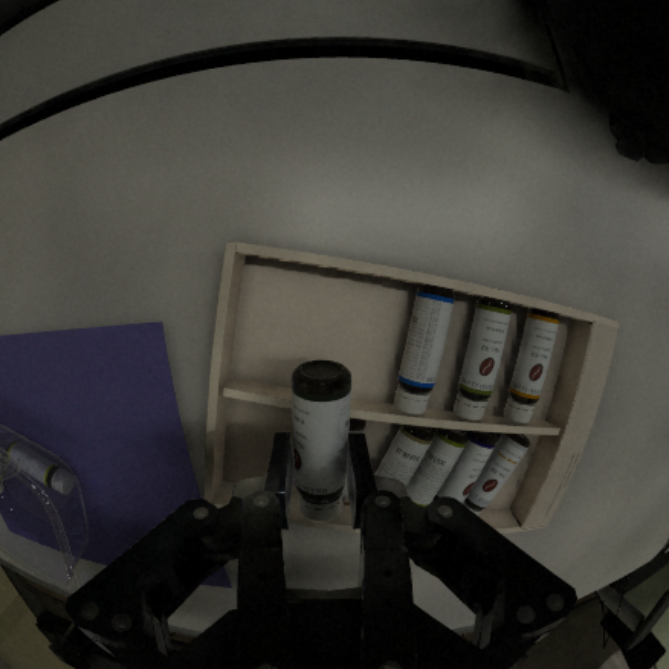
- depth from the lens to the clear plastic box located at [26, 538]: 221 mm
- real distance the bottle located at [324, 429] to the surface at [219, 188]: 165 mm
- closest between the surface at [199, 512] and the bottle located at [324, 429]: The surface at [199, 512]
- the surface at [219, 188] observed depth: 201 mm
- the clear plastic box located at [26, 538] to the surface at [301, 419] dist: 386 mm
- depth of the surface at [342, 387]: 126 mm
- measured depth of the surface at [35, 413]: 224 mm
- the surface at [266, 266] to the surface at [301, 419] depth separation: 80 mm
